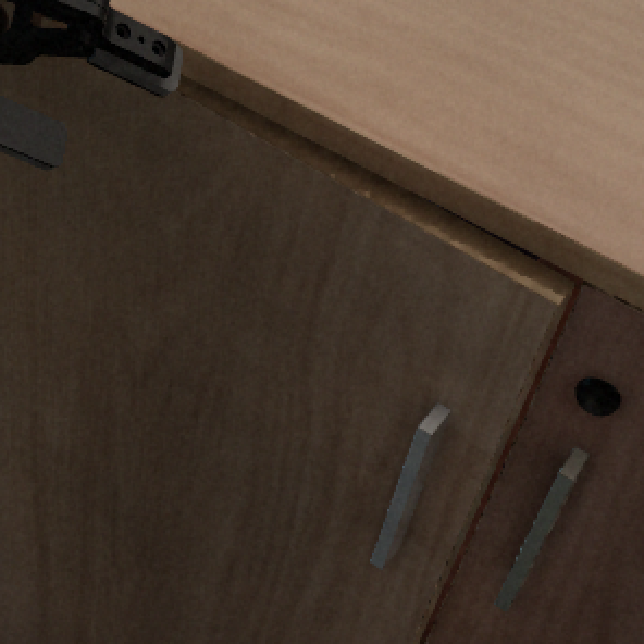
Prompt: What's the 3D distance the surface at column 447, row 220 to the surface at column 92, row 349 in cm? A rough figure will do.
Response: ~30cm

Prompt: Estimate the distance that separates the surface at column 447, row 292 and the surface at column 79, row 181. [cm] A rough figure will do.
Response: ~23cm

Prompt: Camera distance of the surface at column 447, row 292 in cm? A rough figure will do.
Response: ~65cm

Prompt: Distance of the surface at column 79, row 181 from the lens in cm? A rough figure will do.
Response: ~76cm

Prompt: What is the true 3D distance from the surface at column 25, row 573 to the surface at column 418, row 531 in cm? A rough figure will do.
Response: ~46cm

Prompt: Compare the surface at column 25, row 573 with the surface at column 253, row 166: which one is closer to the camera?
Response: the surface at column 253, row 166

